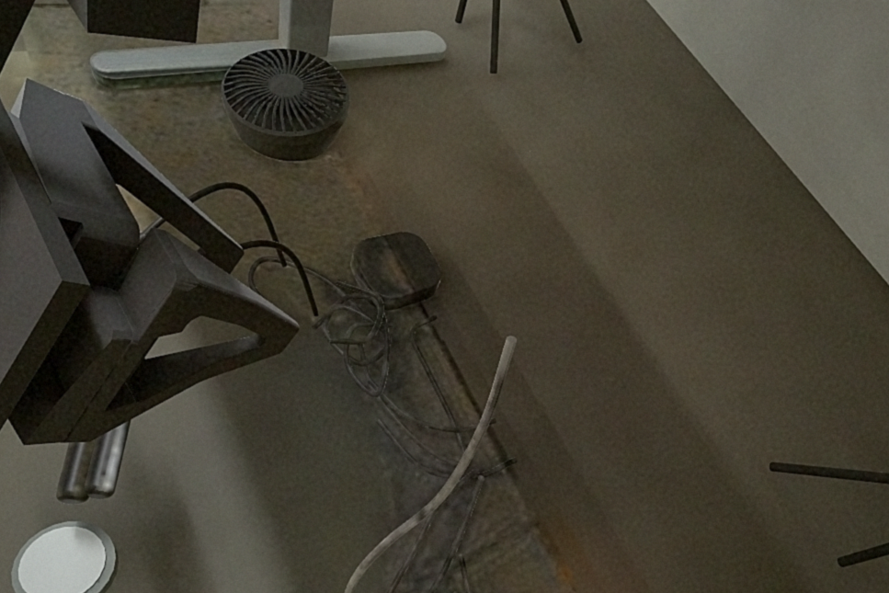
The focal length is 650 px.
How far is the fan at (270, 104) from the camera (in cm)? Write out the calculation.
True size ≈ 20.1 cm
Opposite edges: (223, 104), (349, 104)
Apparent size = 349 − 223 = 126 px
Distance from the camera = focal length × true size / apparent size = 650 × 20.1 / 126 = 103.7 cm
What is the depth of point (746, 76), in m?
1.621
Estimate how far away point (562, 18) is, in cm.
162.7
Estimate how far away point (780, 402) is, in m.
1.174
